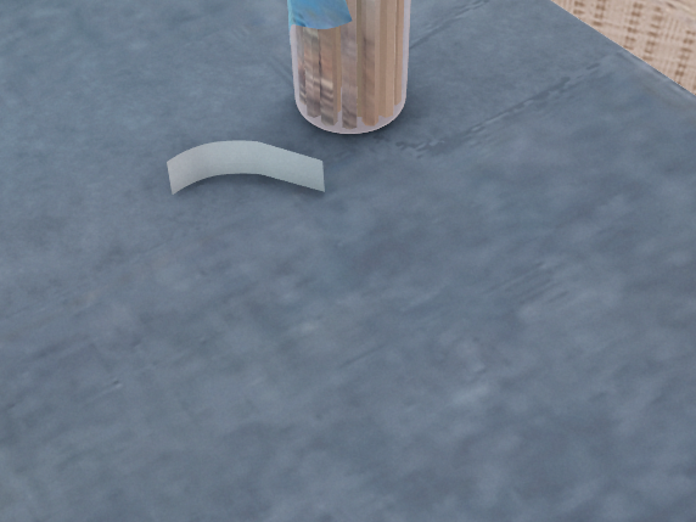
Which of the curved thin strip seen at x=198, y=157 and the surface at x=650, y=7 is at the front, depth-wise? curved thin strip seen at x=198, y=157
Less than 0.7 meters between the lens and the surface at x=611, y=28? No.
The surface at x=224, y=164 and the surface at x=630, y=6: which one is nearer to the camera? surface at x=224, y=164
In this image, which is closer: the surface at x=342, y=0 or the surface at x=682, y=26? surface at x=342, y=0
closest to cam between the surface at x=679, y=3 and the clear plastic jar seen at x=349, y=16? clear plastic jar seen at x=349, y=16
